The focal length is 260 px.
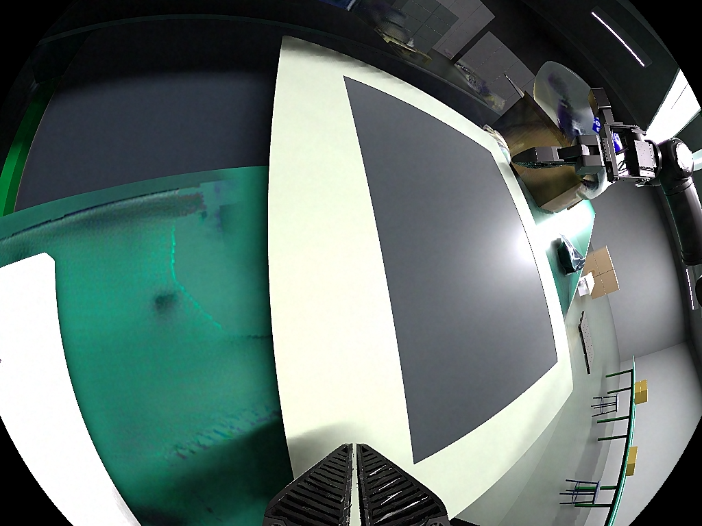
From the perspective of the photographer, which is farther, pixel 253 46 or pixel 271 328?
pixel 253 46

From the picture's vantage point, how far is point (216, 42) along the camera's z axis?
0.26 metres

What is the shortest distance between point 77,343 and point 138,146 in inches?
6.80

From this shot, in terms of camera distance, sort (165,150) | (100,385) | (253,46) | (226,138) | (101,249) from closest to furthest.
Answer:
1. (100,385)
2. (101,249)
3. (165,150)
4. (226,138)
5. (253,46)

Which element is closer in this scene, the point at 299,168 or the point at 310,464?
the point at 310,464

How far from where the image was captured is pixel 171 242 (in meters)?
0.15

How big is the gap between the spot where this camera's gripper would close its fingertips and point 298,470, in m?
0.04

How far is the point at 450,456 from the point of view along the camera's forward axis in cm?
15.2

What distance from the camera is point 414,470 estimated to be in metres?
0.14

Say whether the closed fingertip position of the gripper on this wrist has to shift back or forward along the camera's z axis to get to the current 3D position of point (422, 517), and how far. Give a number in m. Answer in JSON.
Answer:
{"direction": "back", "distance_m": 0.046}

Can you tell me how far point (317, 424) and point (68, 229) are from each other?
20.8cm

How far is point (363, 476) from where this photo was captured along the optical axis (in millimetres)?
76

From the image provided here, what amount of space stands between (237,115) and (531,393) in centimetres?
45.3

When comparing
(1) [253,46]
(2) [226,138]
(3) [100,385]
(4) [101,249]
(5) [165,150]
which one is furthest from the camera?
(1) [253,46]

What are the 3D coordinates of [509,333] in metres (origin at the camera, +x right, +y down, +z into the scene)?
(0.169, 0.076, 0.240)

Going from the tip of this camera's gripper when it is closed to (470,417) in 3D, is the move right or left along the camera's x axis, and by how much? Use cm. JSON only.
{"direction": "right", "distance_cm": 9.7}

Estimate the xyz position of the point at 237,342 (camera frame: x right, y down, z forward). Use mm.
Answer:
(-70, 49, 148)

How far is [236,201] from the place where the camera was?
18.0 cm

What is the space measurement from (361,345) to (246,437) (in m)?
0.09

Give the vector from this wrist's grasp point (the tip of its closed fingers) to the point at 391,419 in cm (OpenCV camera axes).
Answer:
(2.4, 1.1, 4.0)

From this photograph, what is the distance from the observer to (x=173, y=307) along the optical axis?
0.13 m

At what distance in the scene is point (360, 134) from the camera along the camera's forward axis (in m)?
0.23

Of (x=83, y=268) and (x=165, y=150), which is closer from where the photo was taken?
(x=83, y=268)

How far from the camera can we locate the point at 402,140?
0.26 m

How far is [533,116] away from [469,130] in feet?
1.13

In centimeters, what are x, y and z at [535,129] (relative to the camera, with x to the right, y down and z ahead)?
(49.7, -36.0, 52.3)

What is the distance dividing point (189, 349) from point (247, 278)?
0.199ft
